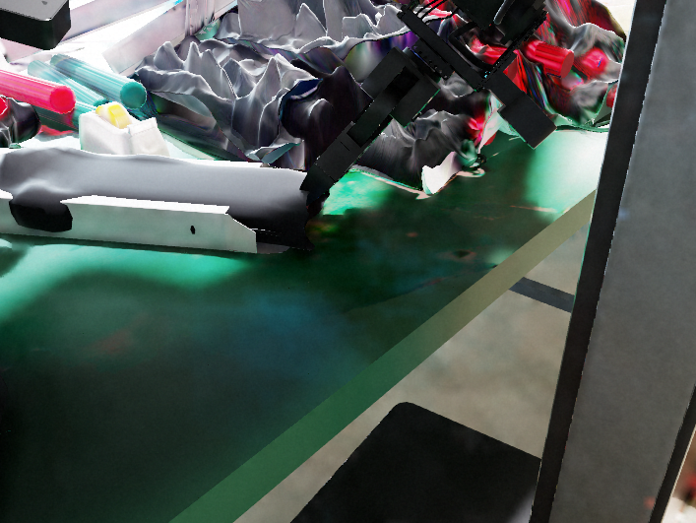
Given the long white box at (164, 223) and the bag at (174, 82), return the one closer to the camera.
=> The long white box
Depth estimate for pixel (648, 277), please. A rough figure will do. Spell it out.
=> Forty-one centimetres
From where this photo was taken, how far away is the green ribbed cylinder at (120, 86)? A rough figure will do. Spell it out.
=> Eighty-nine centimetres
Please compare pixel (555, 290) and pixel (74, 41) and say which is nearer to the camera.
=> Pixel (74, 41)
